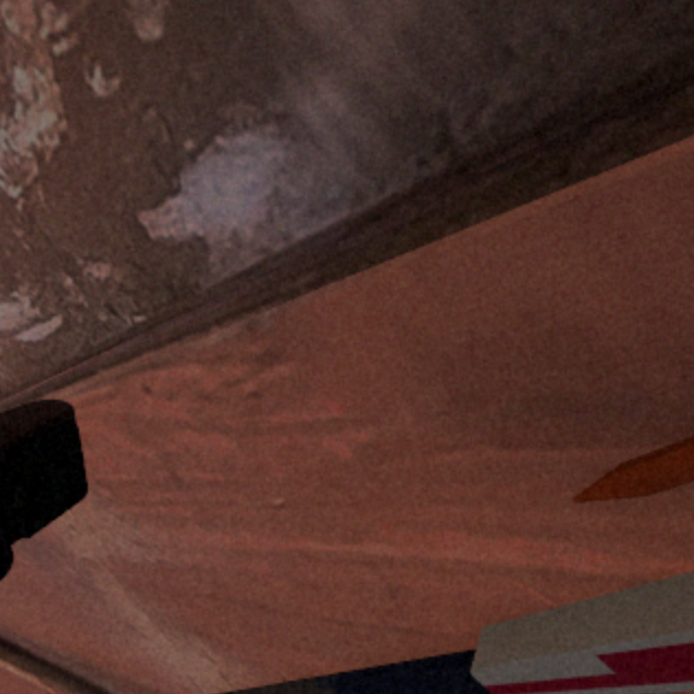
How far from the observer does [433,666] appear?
0.749 ft

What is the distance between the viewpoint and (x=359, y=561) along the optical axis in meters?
0.227

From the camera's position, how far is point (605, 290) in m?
0.126

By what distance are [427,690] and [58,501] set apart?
0.712 ft

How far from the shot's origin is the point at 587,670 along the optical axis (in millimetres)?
169

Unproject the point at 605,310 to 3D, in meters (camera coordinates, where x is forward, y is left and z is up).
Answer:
(0.128, -0.061, 0.008)

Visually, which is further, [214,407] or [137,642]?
[137,642]

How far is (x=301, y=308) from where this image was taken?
165mm

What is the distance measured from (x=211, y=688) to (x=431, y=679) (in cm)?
31.7

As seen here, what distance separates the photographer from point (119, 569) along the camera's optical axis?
38.1 cm

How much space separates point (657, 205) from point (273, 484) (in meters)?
0.174

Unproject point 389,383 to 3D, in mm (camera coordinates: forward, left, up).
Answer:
(166, -13, -13)

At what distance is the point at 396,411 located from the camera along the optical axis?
6.74 inches

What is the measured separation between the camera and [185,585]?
1.103 ft

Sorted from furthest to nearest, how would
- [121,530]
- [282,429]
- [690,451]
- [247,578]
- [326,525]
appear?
[121,530], [247,578], [326,525], [282,429], [690,451]

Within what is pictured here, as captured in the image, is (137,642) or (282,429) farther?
(137,642)

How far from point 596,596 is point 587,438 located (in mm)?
70
